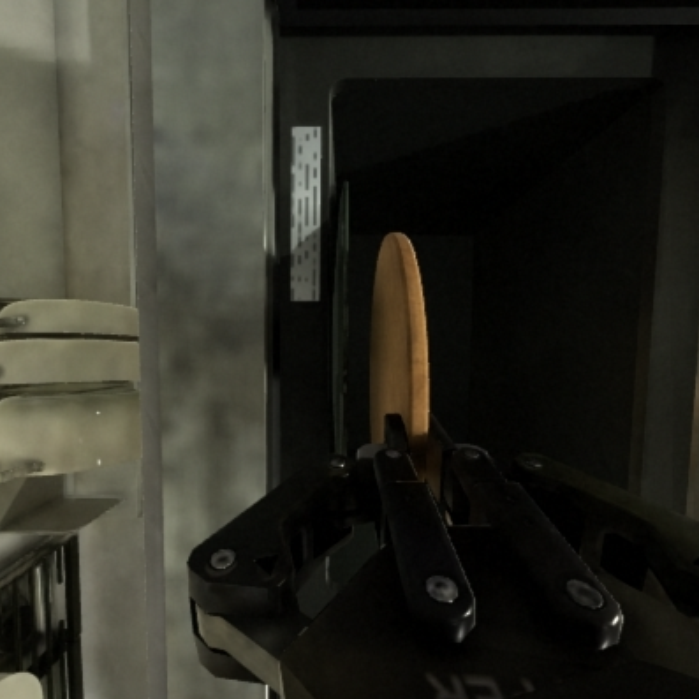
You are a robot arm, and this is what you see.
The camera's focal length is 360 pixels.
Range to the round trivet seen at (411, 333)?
14.9 cm

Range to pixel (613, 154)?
34.0 cm

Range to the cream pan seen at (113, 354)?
58.1 cm

